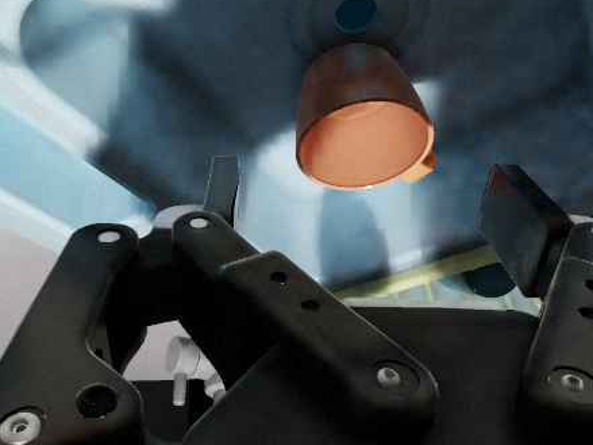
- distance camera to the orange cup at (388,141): 264 millimeters.
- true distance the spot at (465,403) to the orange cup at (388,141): 194 millimeters.
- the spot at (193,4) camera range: 217 millimeters.
